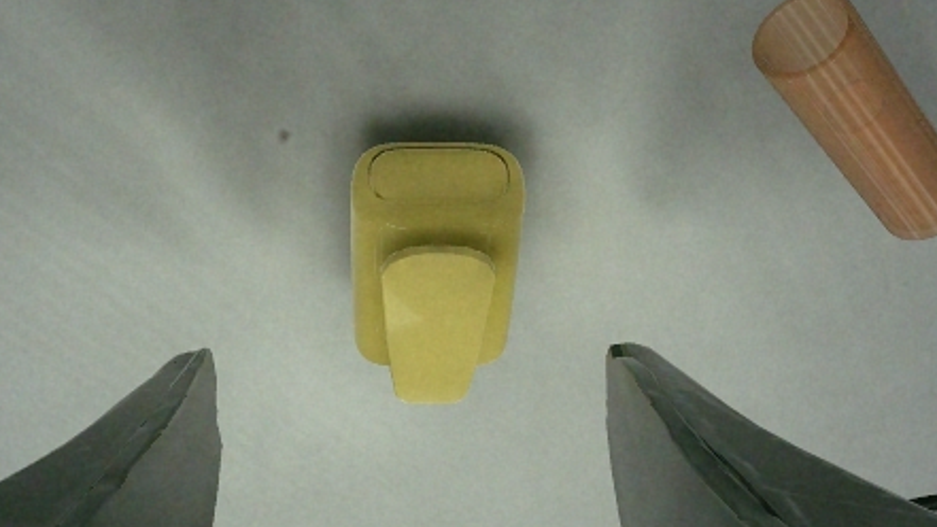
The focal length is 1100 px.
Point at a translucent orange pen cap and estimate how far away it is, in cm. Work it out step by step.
Position in the image: (853, 75)
Endpoints: (823, 150), (905, 85)
Apparent size = √((905 − 823)² + (150 − 85)²) = 105 px
Real size ≈ 1.2 cm
Distance from the camera = focal length × real size ÷ apparent size = 1100 × 1.2 ÷ 105 = 12.6 cm
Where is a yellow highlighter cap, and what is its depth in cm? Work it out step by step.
Position in the image: (421, 262)
Endpoints: (352, 273), (516, 273)
Apparent size = 516 − 352 = 164 px
Real size ≈ 2.3 cm
Distance from the camera = focal length × real size ÷ apparent size = 1100 × 2.3 ÷ 164 = 15.4 cm
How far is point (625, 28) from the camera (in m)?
0.134
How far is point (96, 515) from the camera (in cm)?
9.2
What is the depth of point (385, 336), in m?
0.157
